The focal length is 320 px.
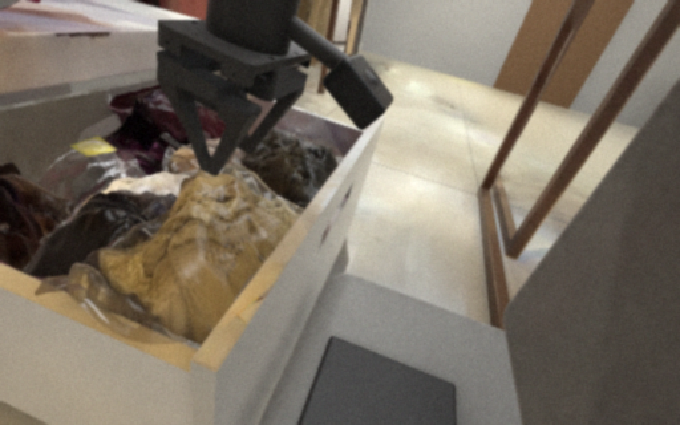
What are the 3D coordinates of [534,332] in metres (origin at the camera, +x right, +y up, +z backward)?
(0.123, -0.076, -0.205)

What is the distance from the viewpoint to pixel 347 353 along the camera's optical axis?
0.360 m

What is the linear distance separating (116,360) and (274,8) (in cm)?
27.4

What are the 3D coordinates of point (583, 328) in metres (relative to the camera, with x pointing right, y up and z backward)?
(0.124, -0.059, -0.165)

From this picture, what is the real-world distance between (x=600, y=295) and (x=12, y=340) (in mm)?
443

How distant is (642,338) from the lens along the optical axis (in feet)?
0.432

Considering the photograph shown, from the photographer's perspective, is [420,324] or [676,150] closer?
[676,150]

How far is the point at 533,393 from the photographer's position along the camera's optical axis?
186mm

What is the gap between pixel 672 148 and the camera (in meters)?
0.149

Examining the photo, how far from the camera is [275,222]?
351 millimetres

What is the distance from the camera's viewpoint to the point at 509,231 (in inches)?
40.02

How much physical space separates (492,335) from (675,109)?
0.358 metres

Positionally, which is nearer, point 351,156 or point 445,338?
point 445,338

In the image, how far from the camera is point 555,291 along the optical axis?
19.8 cm

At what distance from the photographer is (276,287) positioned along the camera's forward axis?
0.851 feet

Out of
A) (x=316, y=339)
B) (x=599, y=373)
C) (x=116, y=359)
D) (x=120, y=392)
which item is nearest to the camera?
(x=599, y=373)

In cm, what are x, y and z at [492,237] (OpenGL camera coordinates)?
(44.8, -7.2, -95.5)

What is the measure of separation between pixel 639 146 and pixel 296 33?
0.206 metres

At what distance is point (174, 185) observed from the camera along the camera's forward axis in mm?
516

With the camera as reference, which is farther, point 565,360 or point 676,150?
point 565,360

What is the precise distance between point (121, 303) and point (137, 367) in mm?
49

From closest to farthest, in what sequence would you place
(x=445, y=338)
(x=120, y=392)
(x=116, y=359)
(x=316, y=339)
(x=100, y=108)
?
(x=116, y=359) < (x=120, y=392) < (x=316, y=339) < (x=445, y=338) < (x=100, y=108)

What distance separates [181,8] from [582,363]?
1411 millimetres
